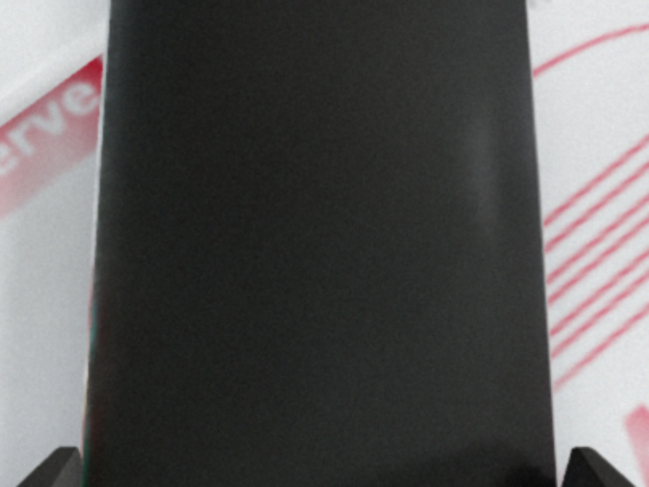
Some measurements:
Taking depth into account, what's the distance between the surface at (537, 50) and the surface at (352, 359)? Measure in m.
0.081m

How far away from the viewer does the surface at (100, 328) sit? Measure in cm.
12.4cm

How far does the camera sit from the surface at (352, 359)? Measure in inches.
5.0in

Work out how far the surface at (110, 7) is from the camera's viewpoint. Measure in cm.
13.4cm

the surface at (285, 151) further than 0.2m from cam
no

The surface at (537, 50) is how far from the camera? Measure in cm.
16.5cm

